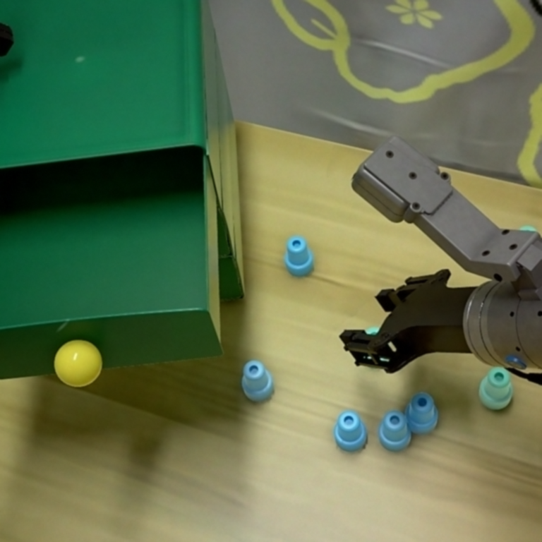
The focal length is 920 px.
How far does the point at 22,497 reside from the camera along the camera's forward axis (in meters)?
0.780

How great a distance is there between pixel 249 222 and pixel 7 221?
252 millimetres

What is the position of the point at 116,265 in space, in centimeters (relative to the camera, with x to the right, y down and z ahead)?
(-11.7, -0.4, 70.1)

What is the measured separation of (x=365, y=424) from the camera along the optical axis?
2.560ft

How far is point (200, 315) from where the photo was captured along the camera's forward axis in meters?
0.599

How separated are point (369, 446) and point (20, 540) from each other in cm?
29.8

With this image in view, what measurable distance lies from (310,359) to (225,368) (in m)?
0.076

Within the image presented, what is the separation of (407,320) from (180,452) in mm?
246

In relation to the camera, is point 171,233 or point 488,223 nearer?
point 488,223

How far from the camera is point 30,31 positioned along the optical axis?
0.744 metres

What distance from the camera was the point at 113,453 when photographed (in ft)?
2.598

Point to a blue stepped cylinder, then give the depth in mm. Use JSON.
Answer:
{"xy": [295, 253], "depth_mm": 834}

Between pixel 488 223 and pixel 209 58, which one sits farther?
pixel 209 58

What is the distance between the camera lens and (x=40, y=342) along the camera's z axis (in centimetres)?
62.0

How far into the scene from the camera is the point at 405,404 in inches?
30.93

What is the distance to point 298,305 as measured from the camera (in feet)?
2.779

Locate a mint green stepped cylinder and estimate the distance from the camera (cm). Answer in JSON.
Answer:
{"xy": [489, 394], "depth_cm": 76.2}

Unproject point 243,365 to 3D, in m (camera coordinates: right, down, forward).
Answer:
(-0.025, 0.084, 0.822)

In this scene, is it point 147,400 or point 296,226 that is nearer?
point 147,400
